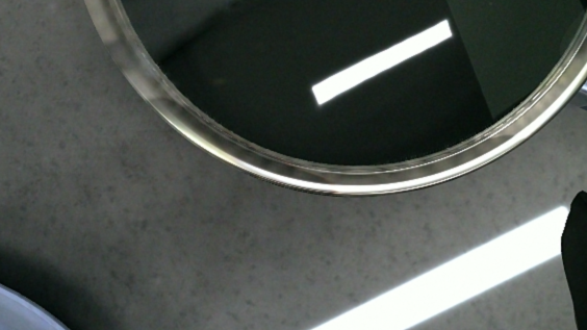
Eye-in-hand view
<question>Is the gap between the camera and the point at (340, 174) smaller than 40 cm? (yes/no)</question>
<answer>Yes.</answer>
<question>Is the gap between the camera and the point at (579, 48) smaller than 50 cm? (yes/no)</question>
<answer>Yes.</answer>
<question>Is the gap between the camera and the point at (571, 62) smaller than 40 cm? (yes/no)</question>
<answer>Yes.</answer>
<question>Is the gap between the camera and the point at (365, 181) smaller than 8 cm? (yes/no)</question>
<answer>No.</answer>
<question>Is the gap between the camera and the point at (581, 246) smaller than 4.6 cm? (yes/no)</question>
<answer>No.</answer>
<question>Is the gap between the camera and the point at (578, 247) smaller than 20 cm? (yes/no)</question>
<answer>Yes.</answer>
